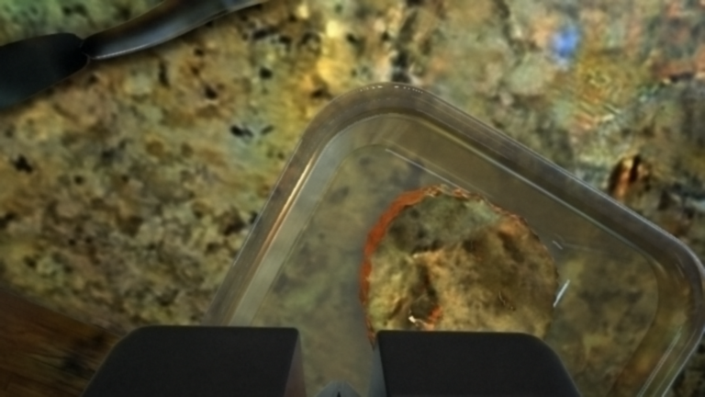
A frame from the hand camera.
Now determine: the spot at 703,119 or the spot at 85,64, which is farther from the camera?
spot at 703,119

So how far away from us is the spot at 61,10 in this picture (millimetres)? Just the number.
172

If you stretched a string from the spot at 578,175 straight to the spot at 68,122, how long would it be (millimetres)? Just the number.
228

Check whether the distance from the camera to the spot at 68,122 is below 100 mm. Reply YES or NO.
NO

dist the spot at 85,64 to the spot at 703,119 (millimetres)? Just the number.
276

